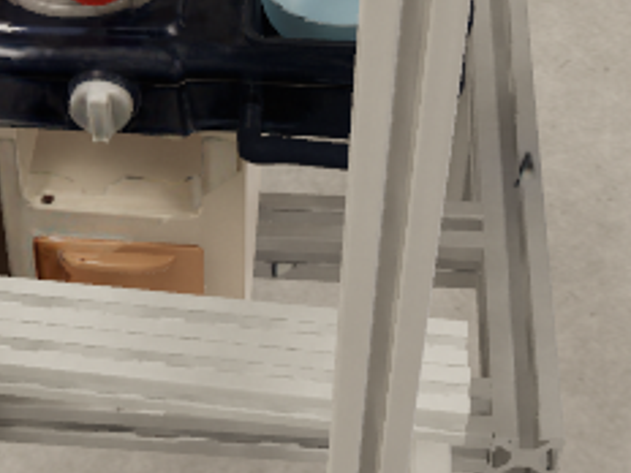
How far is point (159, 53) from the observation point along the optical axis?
2.184 ft

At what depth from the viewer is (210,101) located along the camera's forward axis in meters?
0.69

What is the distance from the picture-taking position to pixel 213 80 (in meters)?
0.67

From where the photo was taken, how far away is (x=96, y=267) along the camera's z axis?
0.76 metres

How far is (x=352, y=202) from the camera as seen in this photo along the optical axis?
0.34 metres

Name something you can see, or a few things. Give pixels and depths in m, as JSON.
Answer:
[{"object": "knob", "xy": [101, 110], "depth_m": 0.658}]

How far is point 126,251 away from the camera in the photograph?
76.0 cm
